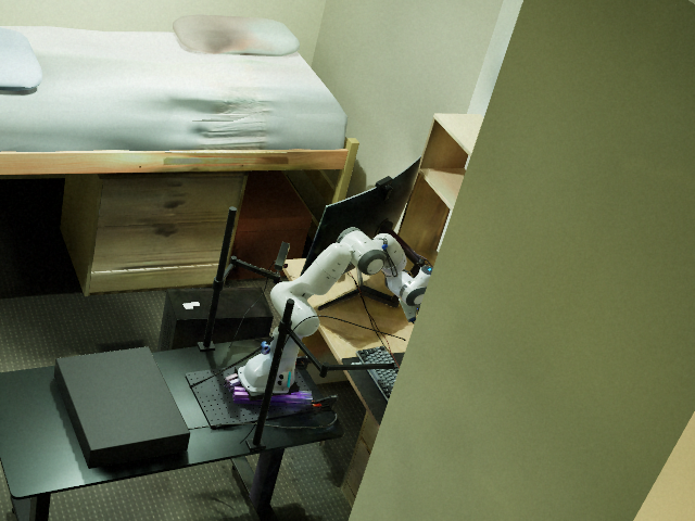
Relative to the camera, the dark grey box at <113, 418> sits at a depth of 12 feet.
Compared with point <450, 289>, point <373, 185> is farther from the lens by 10 feet.
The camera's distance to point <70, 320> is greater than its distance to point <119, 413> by 5 feet.
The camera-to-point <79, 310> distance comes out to 17 feet.
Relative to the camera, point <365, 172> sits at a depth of 19 feet.
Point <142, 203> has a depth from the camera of 17 feet.
